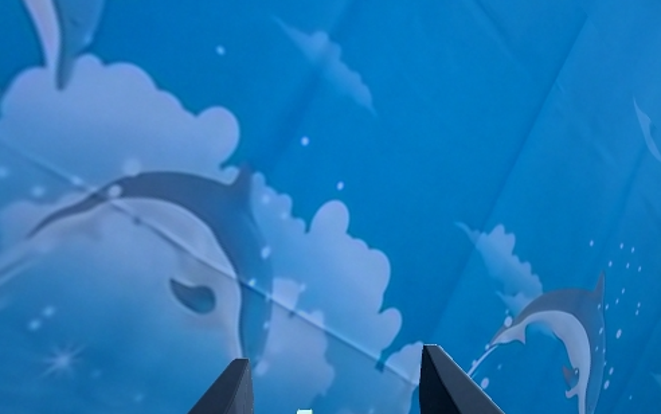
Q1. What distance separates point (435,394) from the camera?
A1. It's about 95 mm away.

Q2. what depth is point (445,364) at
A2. Depth: 98 mm.

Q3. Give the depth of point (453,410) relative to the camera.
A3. Somewhere near 84 mm.

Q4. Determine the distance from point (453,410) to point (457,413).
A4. Estimated: 2 mm.

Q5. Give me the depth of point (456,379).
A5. It's about 92 mm away.

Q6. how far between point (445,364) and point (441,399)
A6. My estimate is 8 mm.

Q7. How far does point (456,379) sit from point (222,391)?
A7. Just about 39 mm.

